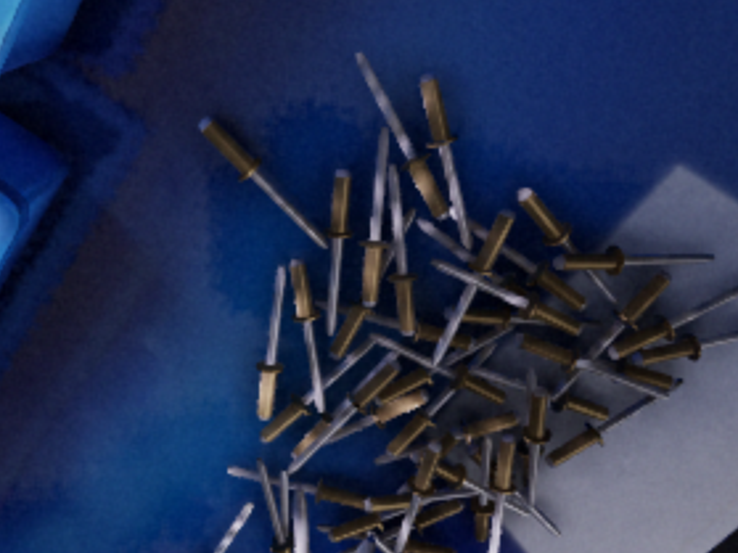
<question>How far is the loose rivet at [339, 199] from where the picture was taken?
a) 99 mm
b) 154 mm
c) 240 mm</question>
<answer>b</answer>
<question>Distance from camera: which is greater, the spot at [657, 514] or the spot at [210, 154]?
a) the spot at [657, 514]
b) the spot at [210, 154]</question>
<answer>a</answer>
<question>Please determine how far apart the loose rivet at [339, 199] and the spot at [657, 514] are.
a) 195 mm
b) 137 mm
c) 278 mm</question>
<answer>b</answer>
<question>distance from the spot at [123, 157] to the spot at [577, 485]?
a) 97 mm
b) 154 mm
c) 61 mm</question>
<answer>b</answer>
